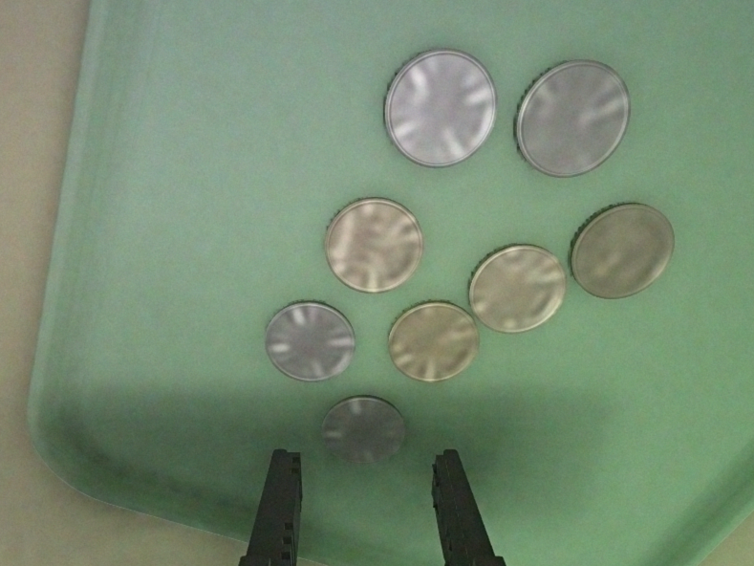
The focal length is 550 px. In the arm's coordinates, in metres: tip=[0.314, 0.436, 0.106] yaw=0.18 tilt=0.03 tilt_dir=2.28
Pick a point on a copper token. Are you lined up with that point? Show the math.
Copper token: at (365, 249)
Going straight down, the gripper lands at: (364, 447)
Error right in the image ≈ 0.000 m
Error up in the image ≈ 0.061 m
Image right, in the arm's axes = (cos(yaw), sin(yaw)) = (cos(0.18), sin(0.18)) = (0.984, 0.179)
Image up, in the arm's axes = (-sin(yaw), cos(yaw)) = (-0.179, 0.984)
Move = error right × image right + error up × image up = 0.000 × (0.984, 0.179) + 0.061 × (-0.179, 0.984) = (-0.011, 0.060) m
Target = tip + move = (0.314, 0.436) + (-0.011, 0.060) = (0.303, 0.496) m
Length of the move = √((-0.011)² + 0.060²) = 0.061 m
Lined up (within 0.02 m)? 0.061 ≥ 0.02, so no
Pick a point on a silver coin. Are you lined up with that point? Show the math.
Silver coin: at (350, 423)
Going straight down, the gripper lands at: (364, 447)
Error right in the image ≈ -0.004 m
Error up in the image ≈ 0.009 m
Image right, in the arm's axes = (cos(yaw), sin(yaw)) = (cos(0.18), sin(0.18)) = (0.984, 0.179)
Image up, in the arm's axes = (-sin(yaw), cos(yaw)) = (-0.179, 0.984)
Move = error right × image right + error up × image up = -0.004 × (0.984, 0.179) + 0.009 × (-0.179, 0.984) = (-0.006, 0.008) m
Target = tip + move = (0.314, 0.436) + (-0.006, 0.008) = (0.308, 0.444) m
Length of the move = √((-0.006)² + 0.008²) = 0.010 m
Lined up (within 0.02 m)? 0.010 < 0.02, so yes
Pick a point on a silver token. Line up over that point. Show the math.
Silver token: at (426, 108)
Going straight down, the gripper lands at: (364, 447)
Error right in the image ≈ 0.012 m
Error up in the image ≈ 0.092 m
Image right, in the arm's axes = (cos(yaw), sin(yaw)) = (cos(0.18), sin(0.18)) = (0.984, 0.179)
Image up, in the arm's axes = (-sin(yaw), cos(yaw)) = (-0.179, 0.984)
Move = error right × image right + error up × image up = 0.012 × (0.984, 0.179) + 0.092 × (-0.179, 0.984) = (-0.005, 0.093) m
Target = tip + move = (0.314, 0.436) + (-0.005, 0.093) = (0.309, 0.529) m
Length of the move = √((-0.005)² + 0.093²) = 0.093 m
Lined up before moving (within 0.02 m)? 0.093 ≥ 0.02, so no
